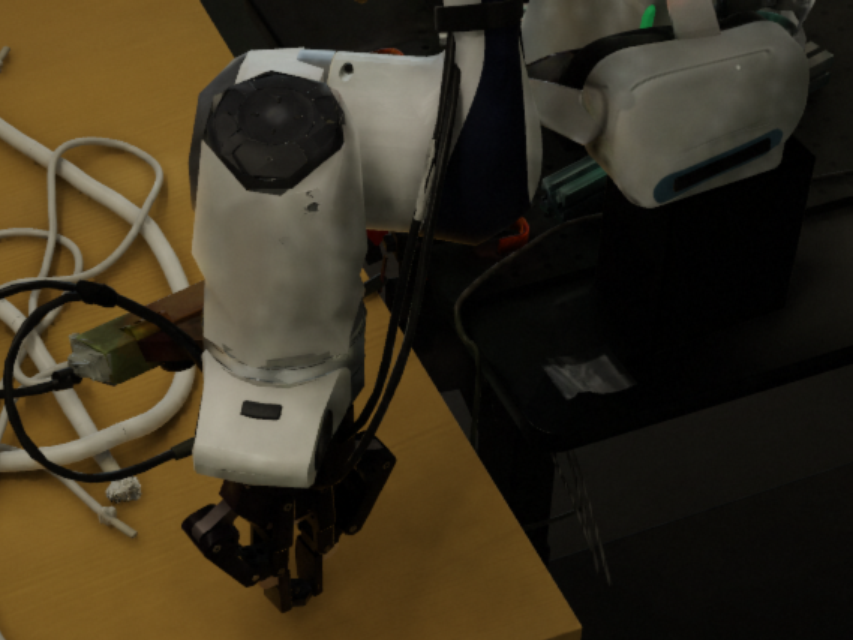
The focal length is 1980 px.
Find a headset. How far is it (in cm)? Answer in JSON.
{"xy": [688, 137], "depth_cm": 125.1}
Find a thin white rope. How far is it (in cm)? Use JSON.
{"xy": [125, 246], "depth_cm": 145.8}
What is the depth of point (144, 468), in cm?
106.1
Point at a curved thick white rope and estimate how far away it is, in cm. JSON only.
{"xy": [128, 432], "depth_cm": 130.5}
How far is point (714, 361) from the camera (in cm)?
138.2
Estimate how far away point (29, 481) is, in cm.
130.7
